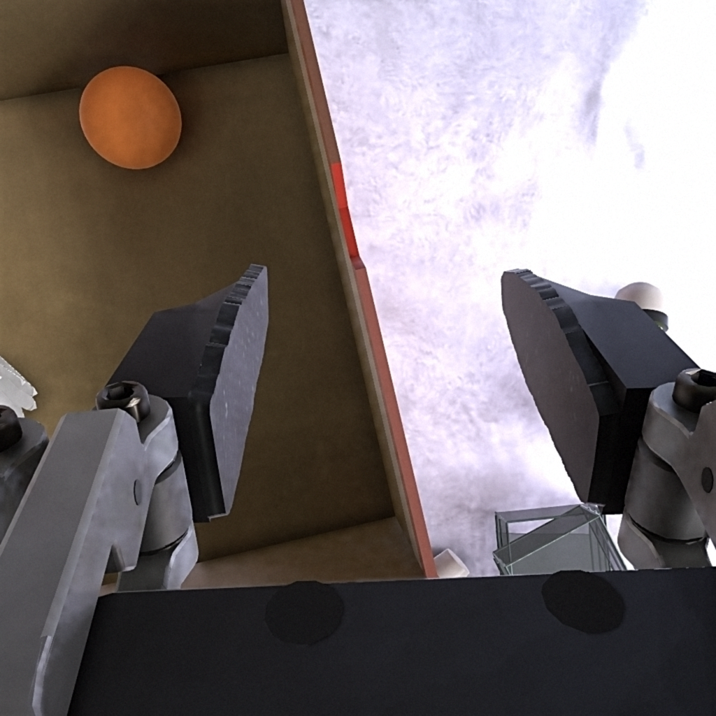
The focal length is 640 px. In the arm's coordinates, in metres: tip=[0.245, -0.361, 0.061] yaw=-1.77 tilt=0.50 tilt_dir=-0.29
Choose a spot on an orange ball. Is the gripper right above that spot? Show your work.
Orange ball: pixel (122, 124)
Where the gripper would land: (371, 302)
Error right in the image ≈ -0.089 m
Error up in the image ≈ 0.079 m
Image right, in the arm's axes = (cos(yaw), sin(yaw)) = (cos(-1.77), sin(-1.77)) = (-0.198, -0.980)
Image up, in the arm's axes = (-sin(yaw), cos(yaw)) = (0.980, -0.198)
Move = error right × image right + error up × image up = -0.089 × (-0.198, -0.980) + 0.079 × (0.980, -0.198) = (0.095, 0.072) m
Goal = tip + move = (0.245, -0.361) + (0.095, 0.072) = (0.340, -0.289) m
Distance to move = √(0.095² + 0.072²) = 0.119 m
Lined up (within 0.02 m)? 0.119 ≥ 0.02, so no
